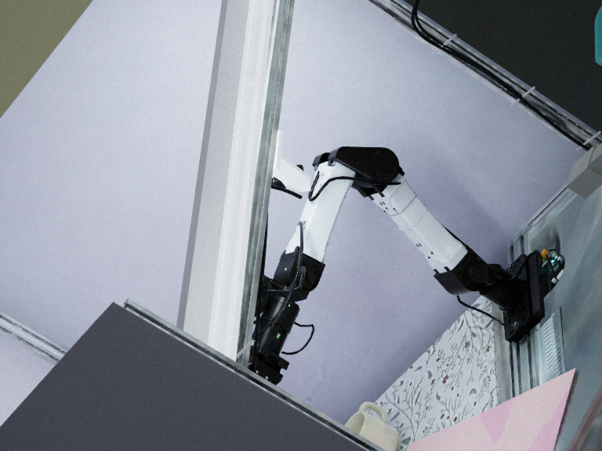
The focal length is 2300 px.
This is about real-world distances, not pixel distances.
**how far the spot at [549, 247] from the spot at [502, 222]**
Roughly 0.18 meters.

**Depth ordering question: the spot at [67, 426] in front of the spot at [415, 165] relative to the camera?**
Yes.

**How far does the camera sit from the spot at [99, 110]?**
Roughly 4.24 meters.

**The spot at [549, 247] closer than 7.1 meters to the lens?**
Yes.

